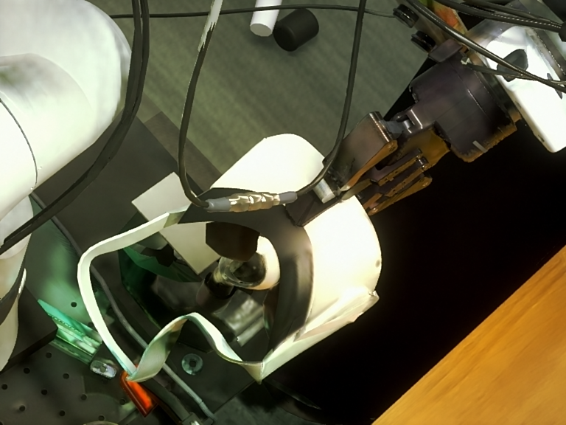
Operator: For this image, determine the depth of the steel washer seen at (198, 360). Reply in plain English.
Robot: Depth: 1.45 metres.
Operator: Find the real distance, not the image one, between the slide nut seen at (110, 370) and the point at (46, 364). Reply in plain English.
Robot: roughly 0.06 metres
Operator: distance the steel washer seen at (198, 360) and the point at (236, 320)
Reply in plain English.
Robot: Approximately 0.06 metres.
Operator: Let me know the depth of the slide nut seen at (110, 370). Reply in plain English.
Robot: I'd say 1.40 metres.
Operator: between the point at (46, 364) and the point at (343, 216) which is further from camera
Reply in plain English.
Robot: Farther: the point at (46, 364)
Operator: Which is more close to camera, the point at (8, 288) or the point at (236, 320)? Reply in plain English.
Robot: I'd say the point at (8, 288).
